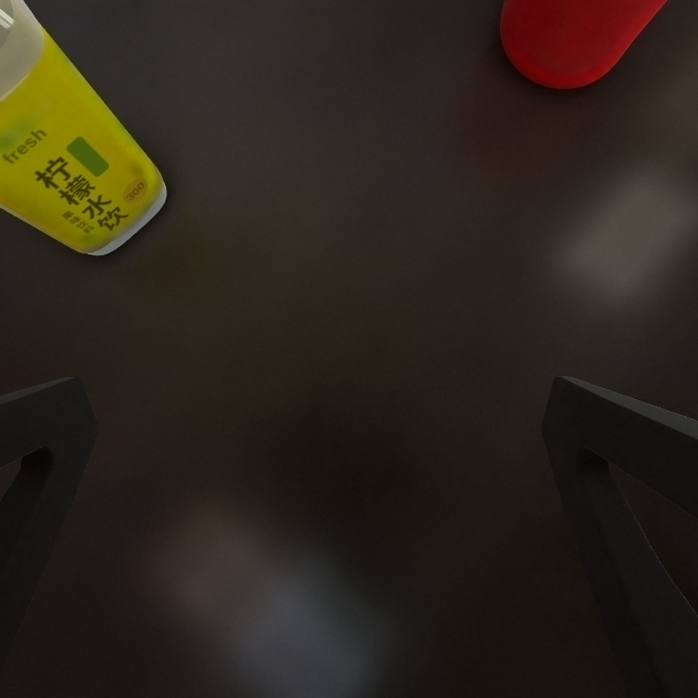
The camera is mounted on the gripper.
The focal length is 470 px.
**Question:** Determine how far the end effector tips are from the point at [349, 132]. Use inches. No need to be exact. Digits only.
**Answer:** 7

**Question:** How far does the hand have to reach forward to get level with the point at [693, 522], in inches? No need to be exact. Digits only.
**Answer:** 3

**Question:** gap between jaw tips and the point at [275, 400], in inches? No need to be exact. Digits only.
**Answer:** 5

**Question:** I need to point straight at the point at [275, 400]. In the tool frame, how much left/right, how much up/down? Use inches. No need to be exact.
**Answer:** left by 1, down by 3

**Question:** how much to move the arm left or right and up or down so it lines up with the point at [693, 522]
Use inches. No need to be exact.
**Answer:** right by 6, down by 5

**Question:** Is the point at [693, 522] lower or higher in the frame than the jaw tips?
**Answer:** lower

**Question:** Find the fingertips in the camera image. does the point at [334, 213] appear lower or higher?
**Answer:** higher

